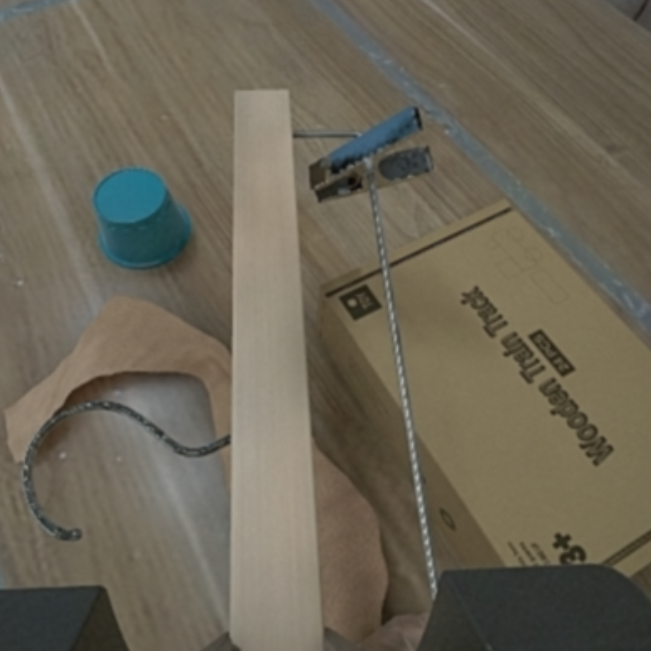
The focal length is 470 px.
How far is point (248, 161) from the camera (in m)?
0.21
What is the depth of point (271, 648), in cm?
13.2
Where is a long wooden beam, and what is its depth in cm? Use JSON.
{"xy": [268, 308], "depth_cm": 17.8}
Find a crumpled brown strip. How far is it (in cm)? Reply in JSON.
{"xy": [149, 345], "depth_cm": 32.5}
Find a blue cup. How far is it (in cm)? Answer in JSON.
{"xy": [128, 215], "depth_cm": 34.1}
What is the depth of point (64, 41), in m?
0.49
